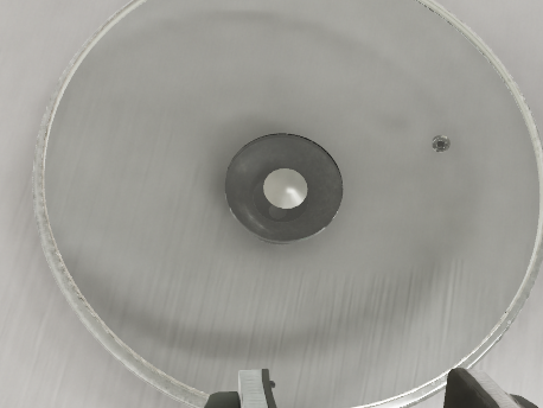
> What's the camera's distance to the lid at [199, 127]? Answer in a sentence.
The lid at [199, 127] lies at roughly 15.3 inches from the camera.
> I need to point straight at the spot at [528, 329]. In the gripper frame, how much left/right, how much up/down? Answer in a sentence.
Aligning the claw with the spot at [528, 329] in gripper coordinates takes 5.3 inches to the right and 2.5 inches down.
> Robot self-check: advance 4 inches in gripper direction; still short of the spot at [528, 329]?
yes
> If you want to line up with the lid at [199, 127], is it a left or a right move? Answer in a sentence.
To reach the lid at [199, 127], the hand has to go left.
